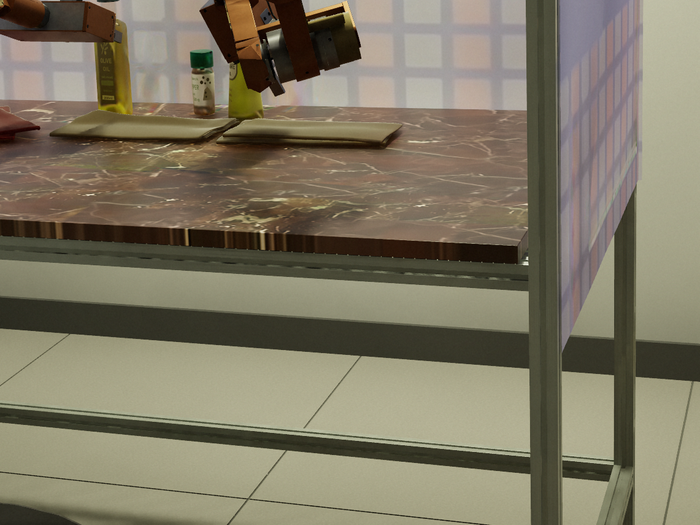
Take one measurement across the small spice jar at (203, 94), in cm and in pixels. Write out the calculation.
Actual span ≈ 7.3 cm
Endpoints: (202, 68), (205, 115)
Span in the image = √((205 − 202)² + (115 − 68)²) = 47 px
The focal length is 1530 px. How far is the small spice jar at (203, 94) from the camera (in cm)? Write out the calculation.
Distance = focal length × actual span / span in the image = 1530 × 7.3 / 47 = 237.6 cm
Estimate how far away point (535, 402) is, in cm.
162.8
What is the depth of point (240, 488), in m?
2.796
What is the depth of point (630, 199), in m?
2.303
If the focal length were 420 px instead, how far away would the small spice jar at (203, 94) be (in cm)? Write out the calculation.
Distance = focal length × actual span / span in the image = 420 × 7.3 / 47 = 65.2 cm
